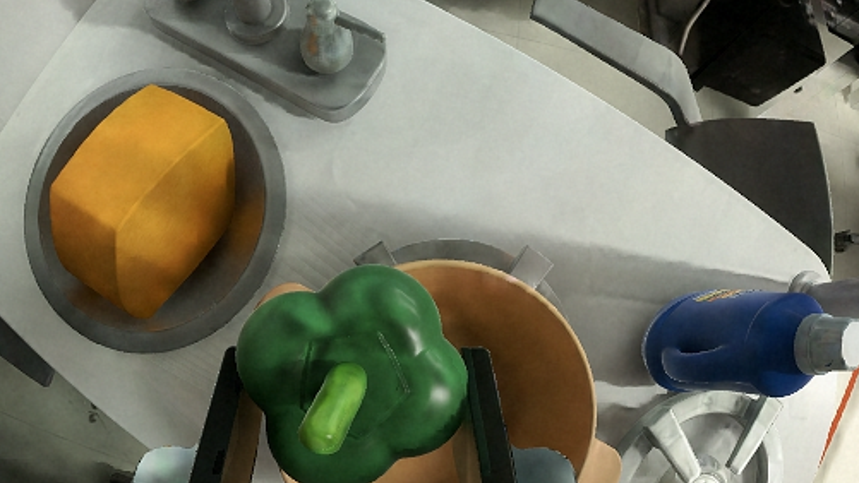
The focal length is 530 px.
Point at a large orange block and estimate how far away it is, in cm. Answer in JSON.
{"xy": [110, 194], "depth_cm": 22.6}
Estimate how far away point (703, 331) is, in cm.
19.8
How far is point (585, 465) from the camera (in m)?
0.168
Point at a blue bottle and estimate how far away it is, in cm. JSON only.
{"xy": [743, 351], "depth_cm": 16.7}
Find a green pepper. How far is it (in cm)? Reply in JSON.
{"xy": [371, 362], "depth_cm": 10.0}
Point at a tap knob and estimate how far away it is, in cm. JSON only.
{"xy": [323, 41], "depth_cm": 24.7}
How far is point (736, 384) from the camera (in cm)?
17.5
